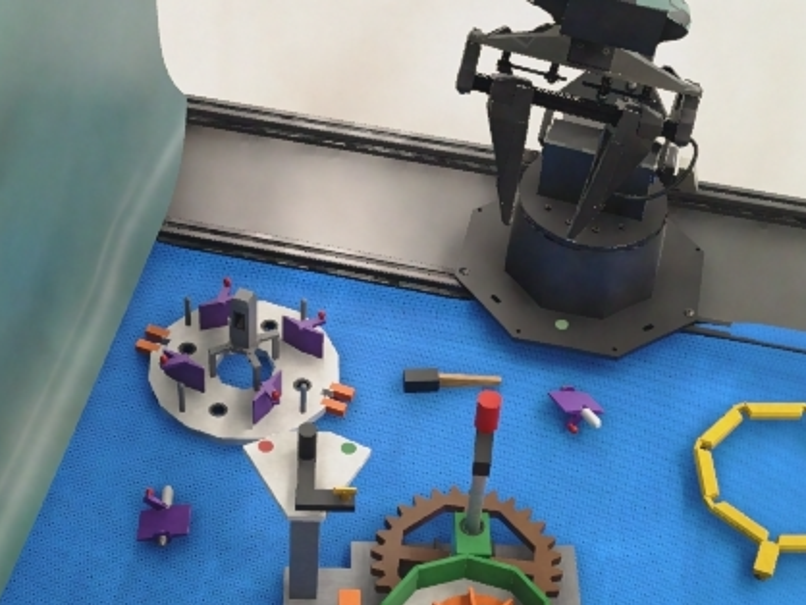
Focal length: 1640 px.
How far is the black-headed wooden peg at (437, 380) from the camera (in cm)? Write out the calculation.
Real span ≈ 8.1 cm
Edge pixels: (403, 380), (501, 380)
Span in pixels = 501 − 403 = 98 px
Distance = focal length × real span / span in pixels = 1640 × 8.1 / 98 = 135.6 cm
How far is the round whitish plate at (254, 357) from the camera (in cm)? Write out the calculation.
Real span ≈ 14.3 cm
Edge pixels: (154, 396), (325, 331)
Span in pixels = √((325 − 154)² + (396 − 331)²) = 183 px
Distance = focal length × real span / span in pixels = 1640 × 14.3 / 183 = 128.2 cm
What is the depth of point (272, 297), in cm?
137.1
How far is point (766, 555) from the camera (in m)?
1.197
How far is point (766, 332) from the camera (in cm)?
135.5
